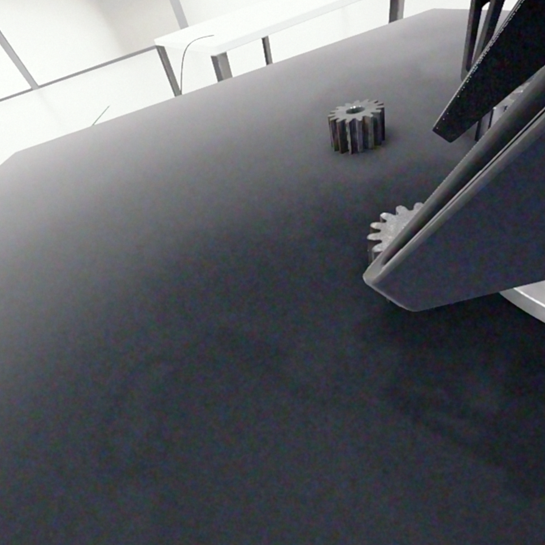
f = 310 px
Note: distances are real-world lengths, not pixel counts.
distance from the spot at pixel <57, 141> to the spot at pixel <222, 43> is roughly 0.66m
The spot at pixel <57, 141> has a depth from the camera of 0.55m.
Relative to the camera, the spot at pixel <222, 43> is deeper than the spot at pixel <276, 263> by 0.78m.
Looking through the camera, the spot at pixel <91, 415> is about 0.13m away.
Along the camera's viewing axis, the spot at pixel <45, 220> is 0.30m out.
From where the picture was taken, the spot at pixel <114, 295> is about 0.19m away.
The straight-line distance between the spot at pixel <398, 412> and the spot at pixel <45, 220> is 0.34m.
Along the camera's viewing axis, the spot at pixel <398, 412> is 0.10m out.
